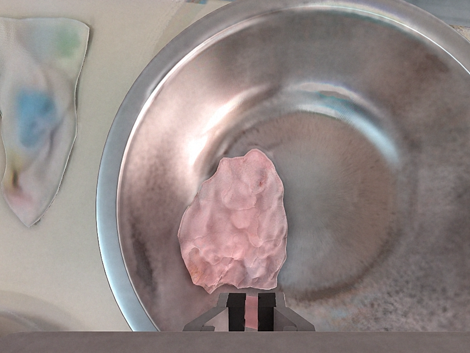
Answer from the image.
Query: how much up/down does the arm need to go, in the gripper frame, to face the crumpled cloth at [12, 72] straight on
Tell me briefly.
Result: Estimate: 15.7 centimetres up.
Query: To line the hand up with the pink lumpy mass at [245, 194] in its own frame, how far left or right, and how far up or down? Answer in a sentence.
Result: Go 0.9 centimetres left and 5.0 centimetres up.
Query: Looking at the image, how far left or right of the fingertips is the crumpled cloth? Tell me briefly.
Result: Roughly 21.9 centimetres left.
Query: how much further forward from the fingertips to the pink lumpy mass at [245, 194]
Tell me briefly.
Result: About 8.2 centimetres.
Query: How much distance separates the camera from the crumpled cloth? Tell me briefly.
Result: About 25.1 centimetres.
